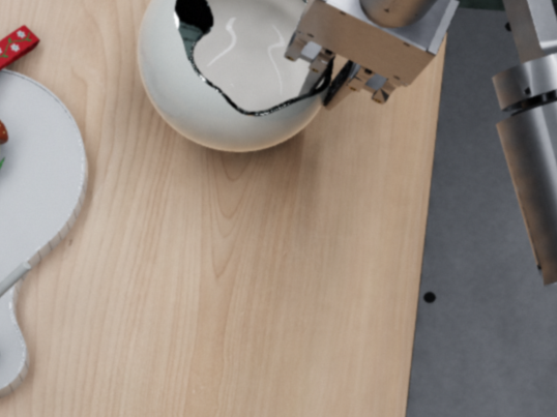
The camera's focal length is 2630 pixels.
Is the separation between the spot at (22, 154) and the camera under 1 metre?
Nope
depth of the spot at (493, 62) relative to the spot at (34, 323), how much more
0.43 metres
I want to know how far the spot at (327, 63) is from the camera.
1.73 metres
